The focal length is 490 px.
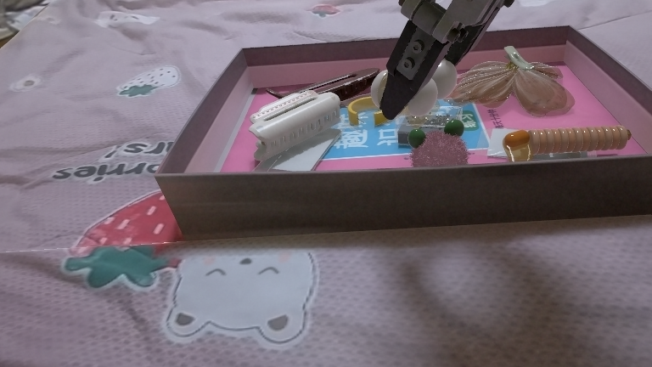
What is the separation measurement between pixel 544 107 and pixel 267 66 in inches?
10.28

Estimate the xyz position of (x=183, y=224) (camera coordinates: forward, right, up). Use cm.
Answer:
(31.6, -9.1, -2.6)

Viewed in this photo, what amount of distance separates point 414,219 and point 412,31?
4.80 inches

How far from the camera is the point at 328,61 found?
0.49 m

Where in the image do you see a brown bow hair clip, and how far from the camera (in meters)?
(482, 84), 0.399 meters

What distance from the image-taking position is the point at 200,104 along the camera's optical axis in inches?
15.01

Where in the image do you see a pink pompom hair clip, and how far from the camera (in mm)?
(431, 149), 311 mm

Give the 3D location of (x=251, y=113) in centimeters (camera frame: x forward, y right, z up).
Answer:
(45.9, -6.9, 6.5)

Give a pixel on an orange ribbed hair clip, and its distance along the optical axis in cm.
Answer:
[576, 140], 32.0 cm

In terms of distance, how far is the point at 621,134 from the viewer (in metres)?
0.32

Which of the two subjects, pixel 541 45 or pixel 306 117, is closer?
pixel 306 117

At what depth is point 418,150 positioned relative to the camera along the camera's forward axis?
321mm

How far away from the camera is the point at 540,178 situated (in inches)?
10.82

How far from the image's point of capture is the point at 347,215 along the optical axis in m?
0.30

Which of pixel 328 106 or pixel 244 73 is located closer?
pixel 328 106

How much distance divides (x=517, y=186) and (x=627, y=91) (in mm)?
152

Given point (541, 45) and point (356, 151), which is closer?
point (356, 151)

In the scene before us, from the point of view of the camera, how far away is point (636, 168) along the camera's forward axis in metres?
0.27

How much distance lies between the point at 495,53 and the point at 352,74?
0.14 metres

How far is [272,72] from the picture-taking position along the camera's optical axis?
49.9 cm
